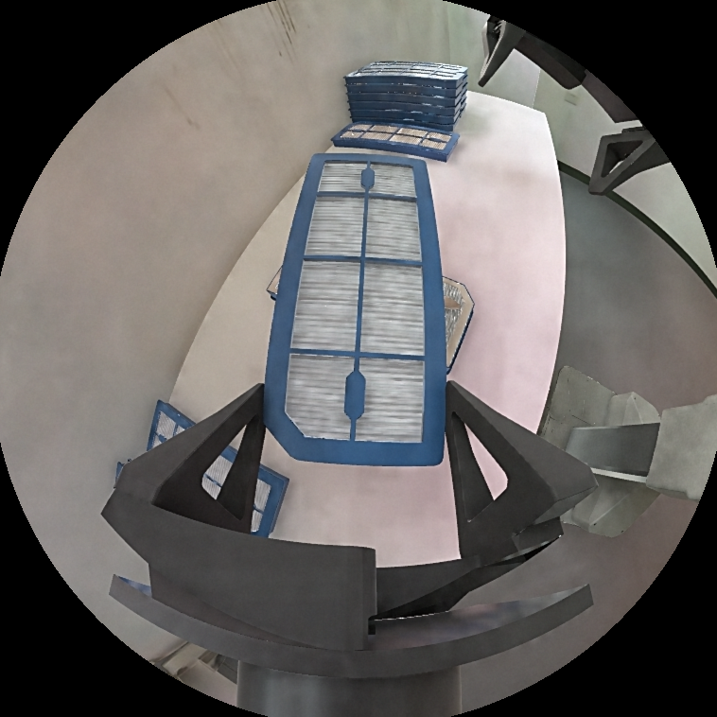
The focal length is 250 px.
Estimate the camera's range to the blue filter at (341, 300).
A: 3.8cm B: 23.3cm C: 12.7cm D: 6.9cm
C: 12.7cm

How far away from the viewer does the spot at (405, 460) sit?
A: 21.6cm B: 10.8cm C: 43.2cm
B: 10.8cm

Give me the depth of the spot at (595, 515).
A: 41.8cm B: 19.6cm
A: 41.8cm

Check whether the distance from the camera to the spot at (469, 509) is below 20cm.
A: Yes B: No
A: Yes

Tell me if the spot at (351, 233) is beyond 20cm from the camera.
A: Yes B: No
B: No

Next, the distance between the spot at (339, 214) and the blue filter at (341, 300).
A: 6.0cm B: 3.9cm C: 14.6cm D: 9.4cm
A: 6.0cm

